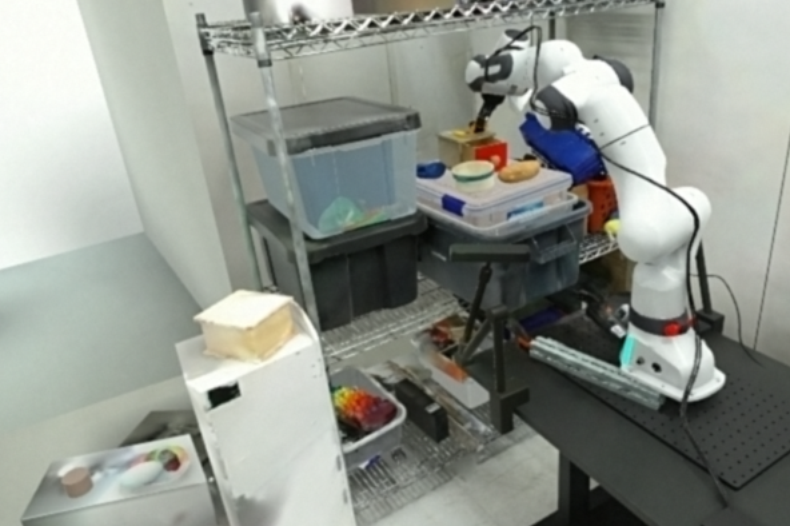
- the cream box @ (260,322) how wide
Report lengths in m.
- 0.26 m.
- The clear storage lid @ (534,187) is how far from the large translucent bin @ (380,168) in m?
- 0.45 m.
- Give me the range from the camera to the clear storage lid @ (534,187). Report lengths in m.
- 1.79 m.
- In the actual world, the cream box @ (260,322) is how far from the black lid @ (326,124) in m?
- 0.55 m.
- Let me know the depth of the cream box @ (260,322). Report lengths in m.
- 1.47 m.
